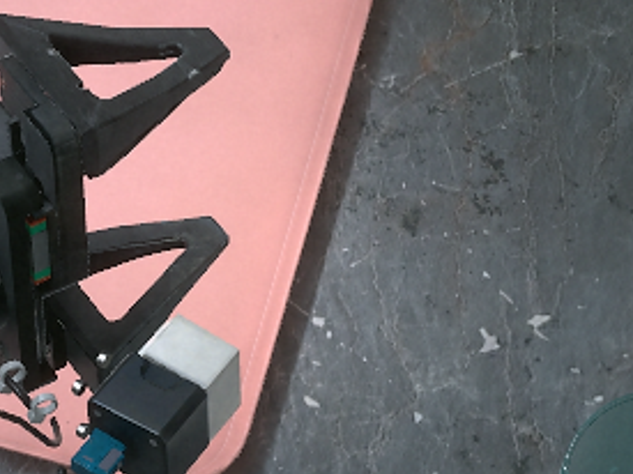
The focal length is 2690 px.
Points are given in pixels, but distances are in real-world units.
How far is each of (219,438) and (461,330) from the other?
117 mm

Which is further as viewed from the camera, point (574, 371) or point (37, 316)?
point (574, 371)

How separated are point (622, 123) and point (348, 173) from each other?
0.13 metres

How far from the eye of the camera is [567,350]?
116.1 centimetres

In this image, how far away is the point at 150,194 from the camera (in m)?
1.17

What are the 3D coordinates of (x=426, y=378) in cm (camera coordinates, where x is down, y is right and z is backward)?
(6.1, 4.7, -115.2)

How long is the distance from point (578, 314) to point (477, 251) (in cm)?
5.1

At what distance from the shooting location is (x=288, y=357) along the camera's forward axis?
1152mm

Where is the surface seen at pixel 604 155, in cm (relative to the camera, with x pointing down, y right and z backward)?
(-3.6, 12.7, -119.9)

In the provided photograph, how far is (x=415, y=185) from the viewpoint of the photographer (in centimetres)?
118.7

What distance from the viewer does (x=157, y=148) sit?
1.18 m

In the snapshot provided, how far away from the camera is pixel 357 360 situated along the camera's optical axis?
1153mm

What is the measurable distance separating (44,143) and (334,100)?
33.8 cm

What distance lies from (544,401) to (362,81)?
168 millimetres

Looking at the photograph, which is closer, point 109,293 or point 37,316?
point 37,316

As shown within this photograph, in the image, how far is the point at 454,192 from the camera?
1.19m

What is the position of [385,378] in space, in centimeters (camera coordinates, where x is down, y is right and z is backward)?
(6.0, 2.9, -115.1)

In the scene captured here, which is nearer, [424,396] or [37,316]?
[37,316]

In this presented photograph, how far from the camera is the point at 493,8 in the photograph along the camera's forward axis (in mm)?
1225

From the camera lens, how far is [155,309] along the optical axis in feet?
3.19
